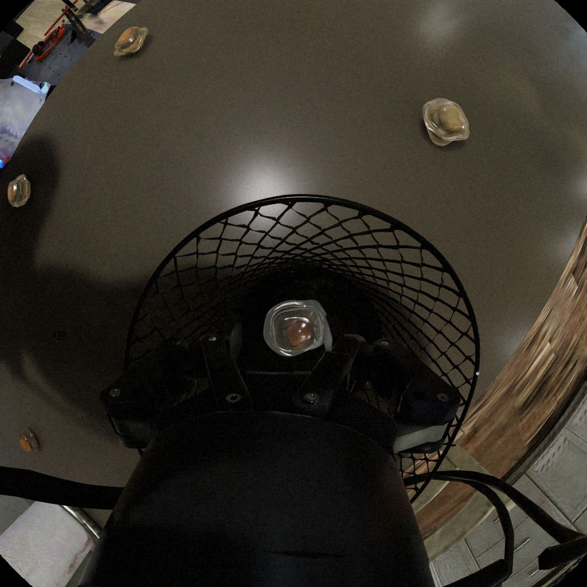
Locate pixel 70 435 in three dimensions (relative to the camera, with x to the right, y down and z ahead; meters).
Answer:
(-0.296, 0.189, 0.236)

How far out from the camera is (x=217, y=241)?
8.03 inches

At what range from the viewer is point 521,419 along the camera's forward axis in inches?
45.95

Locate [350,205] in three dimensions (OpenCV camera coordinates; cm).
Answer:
(2.1, -3.2, 9.3)

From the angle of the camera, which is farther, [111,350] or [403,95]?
[111,350]

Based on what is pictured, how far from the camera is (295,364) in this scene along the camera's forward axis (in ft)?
0.698

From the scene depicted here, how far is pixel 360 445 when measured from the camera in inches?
1.89

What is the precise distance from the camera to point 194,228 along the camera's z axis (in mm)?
203

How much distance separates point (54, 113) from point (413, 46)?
0.428 meters

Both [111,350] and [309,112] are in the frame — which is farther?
[111,350]

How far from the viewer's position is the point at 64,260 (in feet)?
0.689

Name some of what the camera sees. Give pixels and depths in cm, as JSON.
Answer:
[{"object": "black mesh bin", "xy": [272, 288], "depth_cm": 20.3}, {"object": "small plastic container", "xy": [288, 325], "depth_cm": 17.7}]

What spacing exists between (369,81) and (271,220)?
0.525 ft

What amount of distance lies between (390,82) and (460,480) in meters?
0.323

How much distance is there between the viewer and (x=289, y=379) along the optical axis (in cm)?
10.5

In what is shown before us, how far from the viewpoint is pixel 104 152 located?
0.646ft

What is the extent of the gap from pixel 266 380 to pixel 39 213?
0.327 metres

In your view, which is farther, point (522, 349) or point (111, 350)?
point (522, 349)
